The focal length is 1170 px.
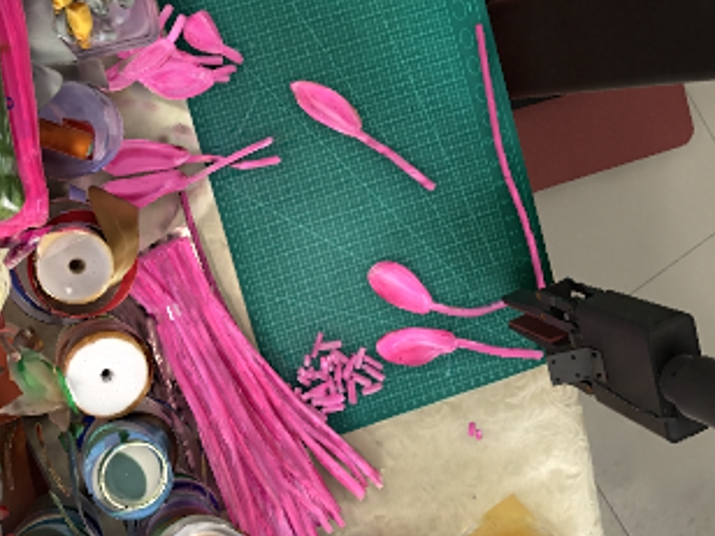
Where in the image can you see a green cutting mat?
(316,233)

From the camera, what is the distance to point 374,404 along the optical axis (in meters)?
1.117

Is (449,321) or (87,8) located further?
(449,321)

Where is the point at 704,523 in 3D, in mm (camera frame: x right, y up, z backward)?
(592, -435, -2082)

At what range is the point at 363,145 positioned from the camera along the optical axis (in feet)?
3.570

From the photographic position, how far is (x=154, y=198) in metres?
1.031

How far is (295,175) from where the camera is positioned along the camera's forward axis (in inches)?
42.28

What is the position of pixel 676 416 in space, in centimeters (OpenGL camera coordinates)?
(23.5, -10.9, -89.3)

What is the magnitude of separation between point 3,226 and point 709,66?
82.3cm

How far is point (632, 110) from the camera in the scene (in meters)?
1.937

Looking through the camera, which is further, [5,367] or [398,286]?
[398,286]

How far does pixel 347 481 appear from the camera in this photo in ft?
3.530

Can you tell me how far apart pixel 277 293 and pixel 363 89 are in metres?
0.206

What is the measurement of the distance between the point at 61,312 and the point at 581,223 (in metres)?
1.244

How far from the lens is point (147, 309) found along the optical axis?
1019 mm

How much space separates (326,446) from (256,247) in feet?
0.632

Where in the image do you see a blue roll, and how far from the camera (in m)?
[91,453], 0.868 m

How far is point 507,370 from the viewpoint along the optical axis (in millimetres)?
1150
